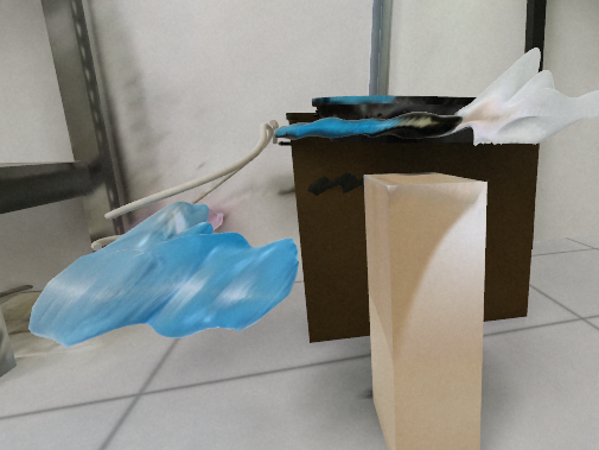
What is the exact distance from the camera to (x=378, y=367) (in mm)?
323

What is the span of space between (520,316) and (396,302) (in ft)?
1.172

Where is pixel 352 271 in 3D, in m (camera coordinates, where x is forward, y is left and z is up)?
(0.483, -0.077, -0.063)

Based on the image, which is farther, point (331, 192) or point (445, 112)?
point (331, 192)

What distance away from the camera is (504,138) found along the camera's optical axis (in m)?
0.243

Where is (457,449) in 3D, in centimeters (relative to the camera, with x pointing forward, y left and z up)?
(26.9, -12.9, -18.4)

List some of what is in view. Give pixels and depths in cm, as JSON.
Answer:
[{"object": "blue plastic bag", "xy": [165, 252], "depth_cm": 39.2}, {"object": "small carton", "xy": [432, 342], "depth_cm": 25.1}, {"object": "white plastic bag", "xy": [514, 111], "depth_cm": 23.5}]

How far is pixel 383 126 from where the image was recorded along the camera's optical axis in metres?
0.338

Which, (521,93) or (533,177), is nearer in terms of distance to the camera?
(521,93)

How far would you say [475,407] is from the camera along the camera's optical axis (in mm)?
259

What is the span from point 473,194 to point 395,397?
0.165 m

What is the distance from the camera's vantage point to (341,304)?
0.495 metres

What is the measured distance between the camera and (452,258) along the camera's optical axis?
235 mm

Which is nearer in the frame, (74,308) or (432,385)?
(432,385)

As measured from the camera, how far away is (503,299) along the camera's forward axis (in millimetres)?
470

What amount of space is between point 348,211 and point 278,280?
0.557 ft

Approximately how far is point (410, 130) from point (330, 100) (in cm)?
11.3

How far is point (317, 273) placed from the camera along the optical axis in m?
0.488
